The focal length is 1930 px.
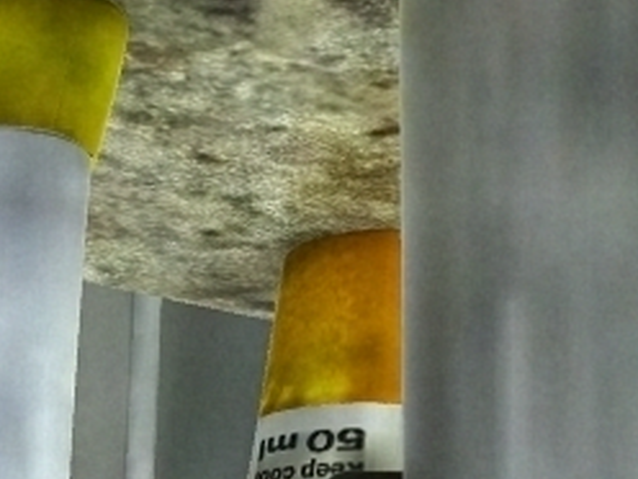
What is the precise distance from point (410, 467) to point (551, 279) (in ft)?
0.071

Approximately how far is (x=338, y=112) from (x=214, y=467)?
761mm

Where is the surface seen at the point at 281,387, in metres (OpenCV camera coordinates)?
(-0.007, 0.028, 0.372)

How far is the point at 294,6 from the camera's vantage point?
29.2 cm

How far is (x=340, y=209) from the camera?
367 millimetres

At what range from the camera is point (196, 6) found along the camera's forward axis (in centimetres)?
29.5

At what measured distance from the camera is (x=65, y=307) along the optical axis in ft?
0.891

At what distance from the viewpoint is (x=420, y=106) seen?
0.493 ft

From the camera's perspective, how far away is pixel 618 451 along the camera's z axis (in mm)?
138

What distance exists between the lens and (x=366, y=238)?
1.220 ft

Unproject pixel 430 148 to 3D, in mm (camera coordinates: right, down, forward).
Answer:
(8, -7, 149)

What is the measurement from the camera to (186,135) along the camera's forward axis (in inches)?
13.42

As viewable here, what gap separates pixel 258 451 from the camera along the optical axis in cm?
37.1

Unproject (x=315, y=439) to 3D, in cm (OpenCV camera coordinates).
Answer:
(-0.1, 3.7, 36.0)
